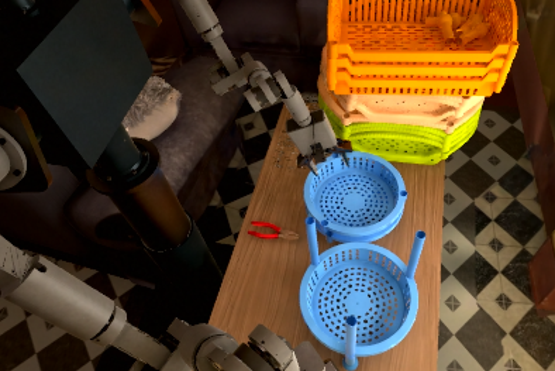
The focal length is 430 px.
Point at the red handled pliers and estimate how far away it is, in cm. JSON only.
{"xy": [288, 233], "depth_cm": 128.1}
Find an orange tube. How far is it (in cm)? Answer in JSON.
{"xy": [445, 20], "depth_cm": 117.6}
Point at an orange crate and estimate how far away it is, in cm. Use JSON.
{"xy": [424, 69], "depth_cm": 106.0}
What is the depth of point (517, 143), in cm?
240.6
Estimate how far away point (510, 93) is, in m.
2.63
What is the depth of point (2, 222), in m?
1.72
